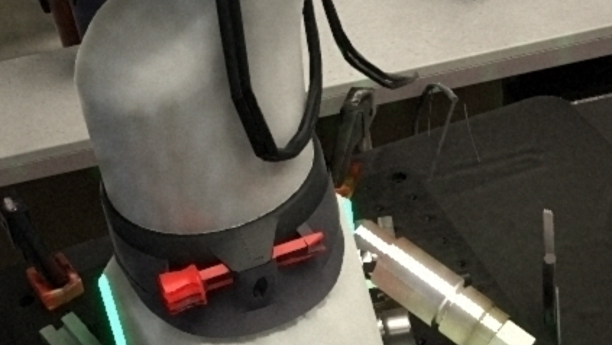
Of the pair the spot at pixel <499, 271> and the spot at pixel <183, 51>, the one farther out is the spot at pixel <499, 271>.
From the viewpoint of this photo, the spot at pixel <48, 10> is 1.137 m away.
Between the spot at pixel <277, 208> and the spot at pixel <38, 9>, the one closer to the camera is the spot at pixel <277, 208>.
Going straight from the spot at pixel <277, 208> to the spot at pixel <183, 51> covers 0.100 m.
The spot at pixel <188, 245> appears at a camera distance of 0.554 m.
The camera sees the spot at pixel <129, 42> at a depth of 0.518 m.
